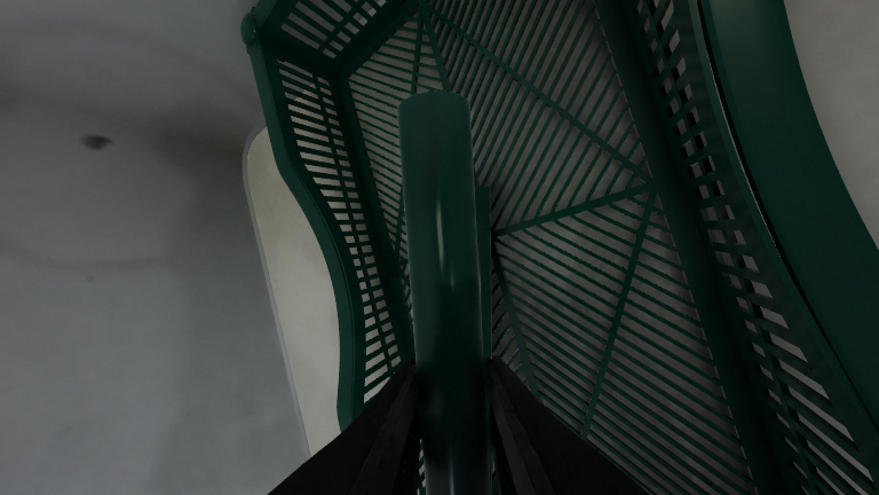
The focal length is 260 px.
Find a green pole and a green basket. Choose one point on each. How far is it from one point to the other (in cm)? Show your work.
Green pole: at (446, 196), depth ≈ 6.5 cm
Green basket: at (802, 210), depth ≈ 7.7 cm
Offset in the image plane ≈ 10.6 cm
Depth offset = 7.7 - 6.5 = 1.2 cm
Straight-line distance = √(offset in the image plane² + depth offset²) = √(10.6² + 1.2²) = 10.7 cm
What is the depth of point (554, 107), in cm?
14.4
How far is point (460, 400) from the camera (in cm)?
6.9
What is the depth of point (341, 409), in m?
0.18
